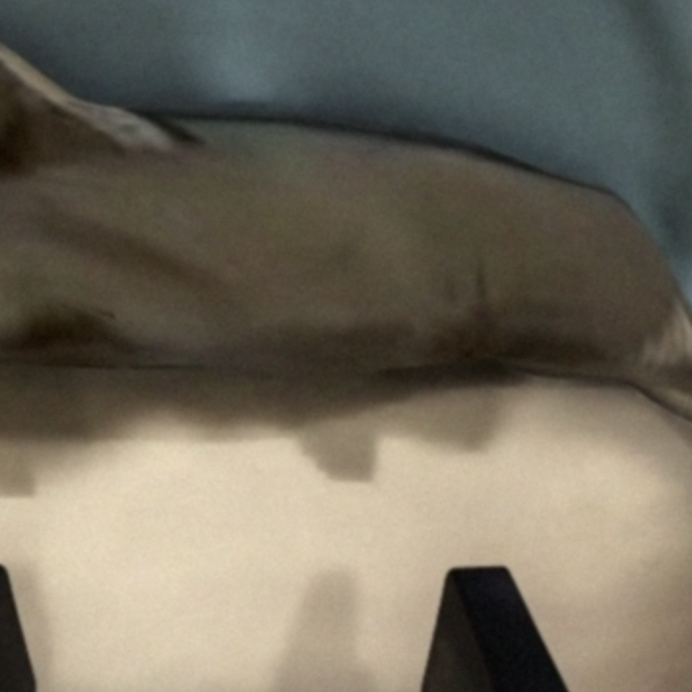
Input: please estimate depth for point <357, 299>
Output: 0.075 meters.
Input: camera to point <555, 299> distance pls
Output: 0.090 meters.
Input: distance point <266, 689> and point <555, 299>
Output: 0.084 meters.
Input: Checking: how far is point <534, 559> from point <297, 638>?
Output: 0.045 meters.
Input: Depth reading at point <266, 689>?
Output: 0.112 meters.
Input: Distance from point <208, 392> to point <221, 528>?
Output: 0.024 meters.
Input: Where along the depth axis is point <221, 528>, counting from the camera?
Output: 0.109 meters.
